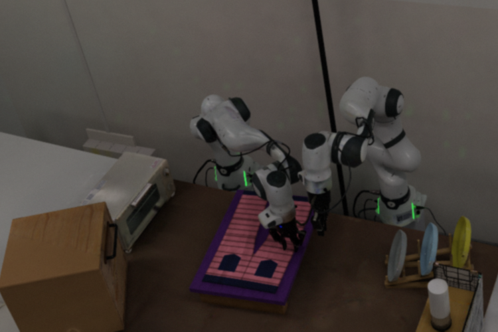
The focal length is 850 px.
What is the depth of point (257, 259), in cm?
308.5
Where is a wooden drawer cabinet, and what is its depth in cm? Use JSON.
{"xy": [65, 283], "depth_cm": 286.2}
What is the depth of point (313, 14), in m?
3.63
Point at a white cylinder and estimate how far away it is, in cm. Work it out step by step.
Position in the image: (443, 308)
Endpoints: (437, 278), (440, 318)
Size in pixels = √((440 − 437)² + (318 − 278)²) = 40 px
Physical size ≈ 13.0 cm
Depth = focal length × physical size ÷ size in pixels = 850 × 13.0 ÷ 40 = 276.2 cm
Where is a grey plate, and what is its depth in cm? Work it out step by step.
Position in the image: (395, 260)
Endpoints: (392, 281), (402, 230)
Size in pixels = √((402 − 392)² + (281 − 230)²) = 52 px
Physical size ≈ 17.8 cm
Depth = focal length × physical size ÷ size in pixels = 850 × 17.8 ÷ 52 = 291.0 cm
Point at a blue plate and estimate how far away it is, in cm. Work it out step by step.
Position in the image: (432, 230)
Endpoints: (425, 274), (432, 223)
Size in pixels = √((432 − 425)² + (274 − 223)²) = 51 px
Physical size ≈ 17.8 cm
Depth = focal length × physical size ÷ size in pixels = 850 × 17.8 ÷ 51 = 296.7 cm
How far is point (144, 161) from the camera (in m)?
3.50
